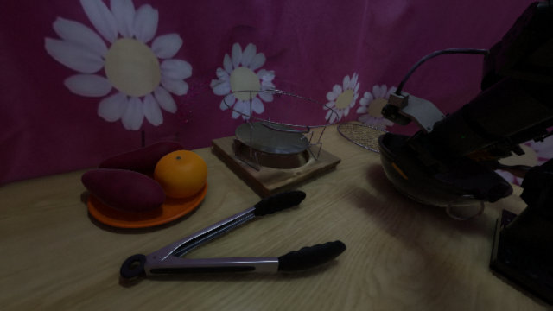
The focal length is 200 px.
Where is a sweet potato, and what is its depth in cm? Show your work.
Position in the image: (130, 199)
Edges: (84, 185), (165, 195)
Span in pixels = sqrt((165 - 84)**2 + (195 - 185)**2) = 82 px
True span ~ 10.5 cm
Distance = focal length * true span / span in pixels = 200 * 10.5 / 82 = 25.6 cm
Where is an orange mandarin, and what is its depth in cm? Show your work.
Position in the image: (188, 171)
Edges: (167, 154), (196, 192)
Span in pixels = sqrt((196 - 167)**2 + (192 - 154)**2) = 48 px
True span ~ 7.1 cm
Distance = focal length * true span / span in pixels = 200 * 7.1 / 48 = 29.6 cm
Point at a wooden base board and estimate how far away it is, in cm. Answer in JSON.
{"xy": [275, 179], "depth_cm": 36.1}
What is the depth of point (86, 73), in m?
0.269
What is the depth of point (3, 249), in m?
0.211
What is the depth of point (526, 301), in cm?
26.1
